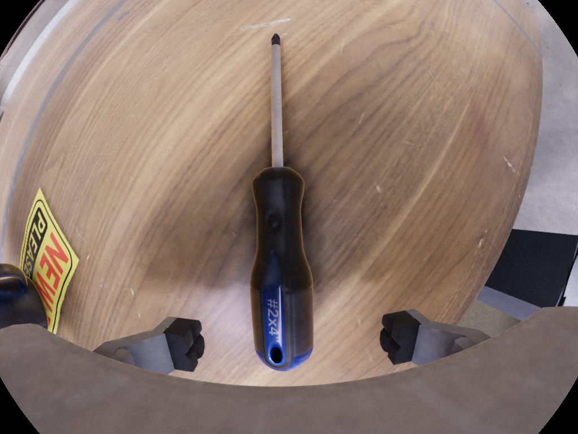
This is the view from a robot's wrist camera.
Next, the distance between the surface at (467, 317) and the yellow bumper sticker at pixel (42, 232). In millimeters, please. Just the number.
1763
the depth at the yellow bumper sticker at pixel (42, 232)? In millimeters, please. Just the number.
128
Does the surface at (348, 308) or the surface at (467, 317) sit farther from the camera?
surface at (467, 317)
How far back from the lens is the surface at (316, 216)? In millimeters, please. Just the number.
135
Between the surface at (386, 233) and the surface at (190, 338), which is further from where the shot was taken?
surface at (386, 233)
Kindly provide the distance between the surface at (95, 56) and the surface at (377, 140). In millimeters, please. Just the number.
275
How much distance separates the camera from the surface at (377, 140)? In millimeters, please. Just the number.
134
